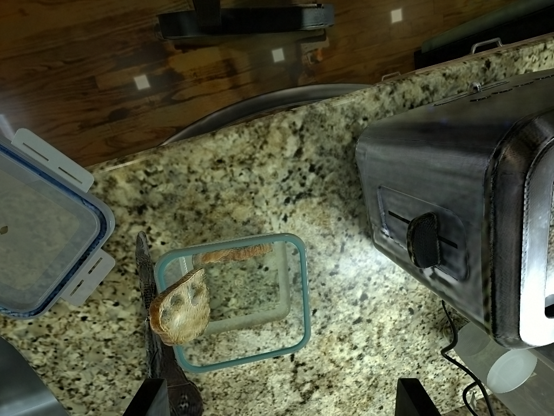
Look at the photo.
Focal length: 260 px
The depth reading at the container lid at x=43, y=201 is 0.28 metres.
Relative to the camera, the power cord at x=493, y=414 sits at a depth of 0.40 metres.
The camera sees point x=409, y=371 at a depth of 0.47 metres.
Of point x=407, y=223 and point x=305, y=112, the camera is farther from point x=305, y=112.
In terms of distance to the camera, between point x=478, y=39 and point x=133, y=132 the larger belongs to point x=133, y=132.
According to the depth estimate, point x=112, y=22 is 0.97 metres from the camera.
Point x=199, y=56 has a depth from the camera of 1.06 metres.
